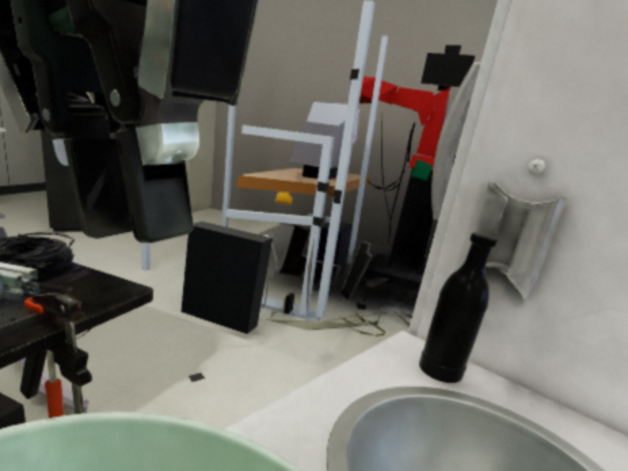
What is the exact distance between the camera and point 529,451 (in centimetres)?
25.6

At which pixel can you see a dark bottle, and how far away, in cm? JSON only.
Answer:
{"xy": [450, 310], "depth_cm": 28.5}

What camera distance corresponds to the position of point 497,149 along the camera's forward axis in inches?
12.28

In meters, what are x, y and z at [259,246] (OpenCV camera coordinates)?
(-0.267, 0.071, 1.950)

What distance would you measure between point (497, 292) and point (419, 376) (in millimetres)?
86

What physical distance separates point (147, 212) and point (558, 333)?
28.5cm

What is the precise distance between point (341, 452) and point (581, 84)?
10.35 inches

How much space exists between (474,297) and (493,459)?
106 millimetres

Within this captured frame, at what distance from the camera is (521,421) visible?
0.863 ft

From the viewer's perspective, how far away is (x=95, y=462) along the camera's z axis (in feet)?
0.325

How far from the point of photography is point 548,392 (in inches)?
11.80

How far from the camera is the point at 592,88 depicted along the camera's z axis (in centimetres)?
27.7

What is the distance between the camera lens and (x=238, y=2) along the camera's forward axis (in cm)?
12.0

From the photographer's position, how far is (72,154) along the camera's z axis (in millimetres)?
150

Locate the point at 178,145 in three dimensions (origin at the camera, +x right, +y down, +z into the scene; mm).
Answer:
(-43, -27, 132)
